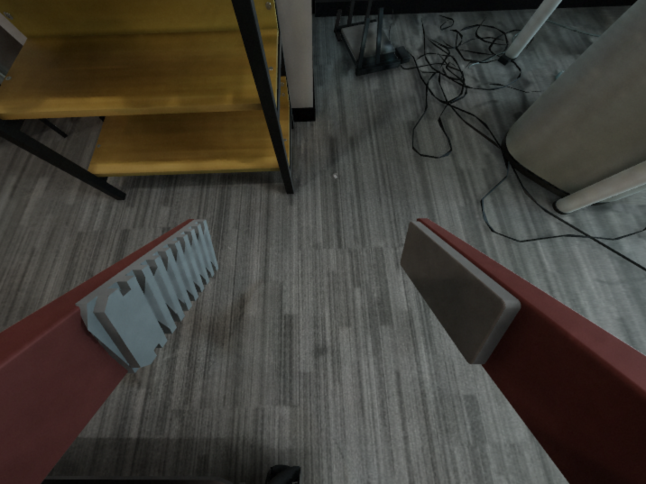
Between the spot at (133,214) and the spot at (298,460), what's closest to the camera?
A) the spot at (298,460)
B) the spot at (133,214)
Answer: A
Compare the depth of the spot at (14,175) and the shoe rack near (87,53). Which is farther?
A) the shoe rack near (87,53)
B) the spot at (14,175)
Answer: B
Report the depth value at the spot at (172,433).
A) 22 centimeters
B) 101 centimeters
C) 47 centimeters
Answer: C
